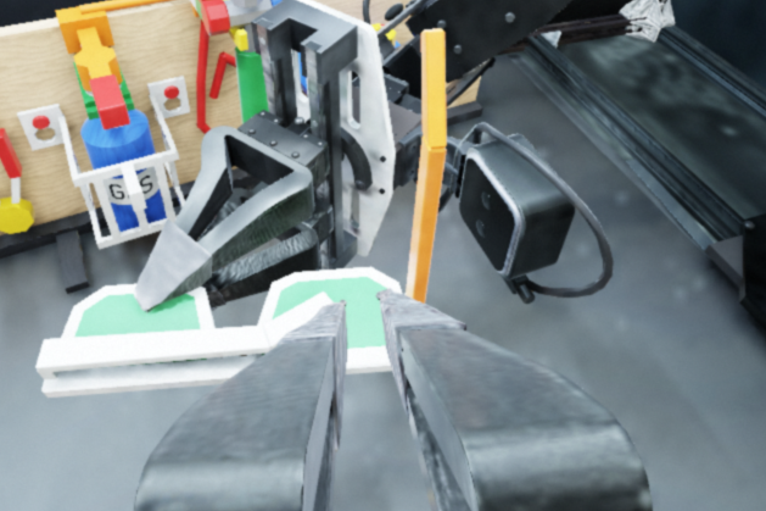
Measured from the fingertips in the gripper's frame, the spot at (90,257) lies 197 millimetres to the left, 167 millimetres down and 291 millimetres forward.
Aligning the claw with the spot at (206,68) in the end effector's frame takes 99 millimetres to the left and 25 millimetres down.
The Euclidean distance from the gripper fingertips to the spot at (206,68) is 345 millimetres.
